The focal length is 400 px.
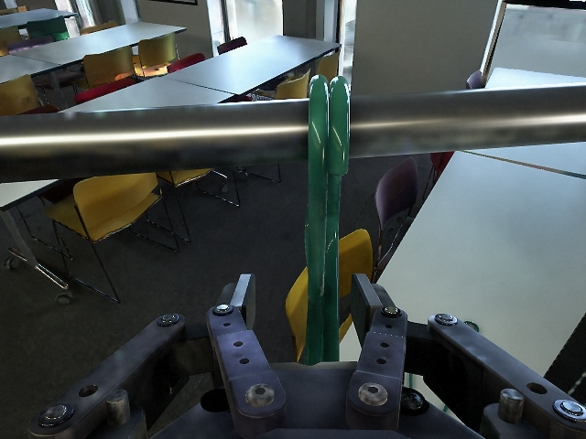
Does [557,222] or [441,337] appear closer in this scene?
[441,337]

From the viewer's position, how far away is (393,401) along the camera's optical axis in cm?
8.9

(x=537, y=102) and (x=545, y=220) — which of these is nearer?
(x=537, y=102)

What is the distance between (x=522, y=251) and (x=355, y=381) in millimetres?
1481

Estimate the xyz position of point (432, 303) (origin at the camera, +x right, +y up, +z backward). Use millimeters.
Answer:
(418, -251, -1184)

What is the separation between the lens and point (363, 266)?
59.03 inches

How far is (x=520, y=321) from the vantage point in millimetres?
1126

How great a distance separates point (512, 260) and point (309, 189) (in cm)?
139.0

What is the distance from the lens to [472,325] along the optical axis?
43.82 inches

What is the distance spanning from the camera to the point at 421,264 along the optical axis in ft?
4.314

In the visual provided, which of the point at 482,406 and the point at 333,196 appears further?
the point at 333,196

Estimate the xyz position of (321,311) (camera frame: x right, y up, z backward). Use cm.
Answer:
(1.5, -4.8, -20.8)

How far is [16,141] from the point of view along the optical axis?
0.468 ft

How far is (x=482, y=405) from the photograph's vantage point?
11.5cm

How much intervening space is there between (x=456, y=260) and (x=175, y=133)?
4.375 ft

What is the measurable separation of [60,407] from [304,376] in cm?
6.1

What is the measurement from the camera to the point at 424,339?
13.6 centimetres
